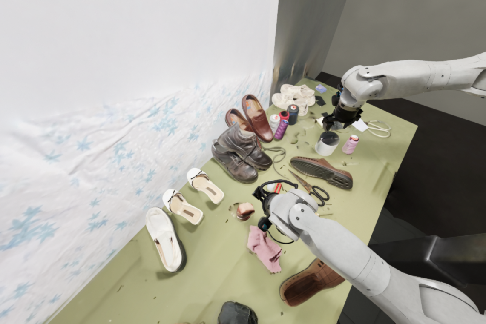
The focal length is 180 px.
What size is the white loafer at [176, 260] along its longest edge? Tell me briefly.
Along its longest axis, the white loafer at [176, 260] measures 286mm.
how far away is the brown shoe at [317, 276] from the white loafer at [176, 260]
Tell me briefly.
The 3D distance between the white loafer at [176, 260] and the brown shoe at [317, 276] comes to 491mm.
